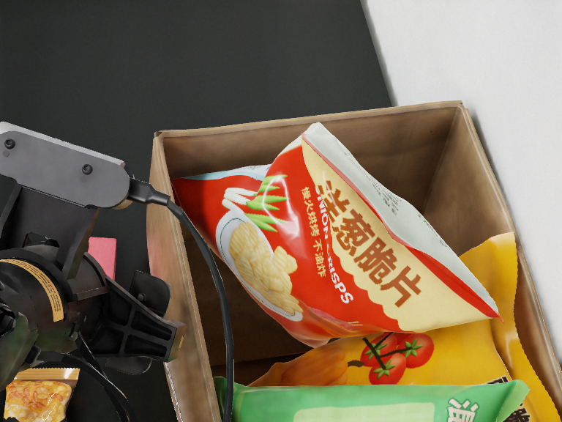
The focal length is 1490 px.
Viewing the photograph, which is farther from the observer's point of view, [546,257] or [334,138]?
[546,257]

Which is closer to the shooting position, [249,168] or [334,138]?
[334,138]

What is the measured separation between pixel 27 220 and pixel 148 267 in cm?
29.1

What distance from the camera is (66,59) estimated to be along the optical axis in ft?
3.74

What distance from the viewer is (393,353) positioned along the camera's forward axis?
2.960 ft

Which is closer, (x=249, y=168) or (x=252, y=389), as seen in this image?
(x=252, y=389)

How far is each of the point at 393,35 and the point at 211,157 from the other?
246mm

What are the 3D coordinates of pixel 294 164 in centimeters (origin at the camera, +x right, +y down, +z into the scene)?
(0.8, -2.8, 88.7)

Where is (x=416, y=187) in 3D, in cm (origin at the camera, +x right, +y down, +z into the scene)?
(9.6, -1.6, 106.5)

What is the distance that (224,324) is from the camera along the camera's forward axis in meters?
0.78

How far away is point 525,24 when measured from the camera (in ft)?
2.91

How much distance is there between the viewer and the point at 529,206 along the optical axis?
3.015ft

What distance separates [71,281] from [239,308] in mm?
291

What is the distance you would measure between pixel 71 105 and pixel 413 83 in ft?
0.84

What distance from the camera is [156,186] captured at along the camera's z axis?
94.6 cm

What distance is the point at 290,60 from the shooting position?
1163 millimetres

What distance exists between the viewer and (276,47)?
1.17 m
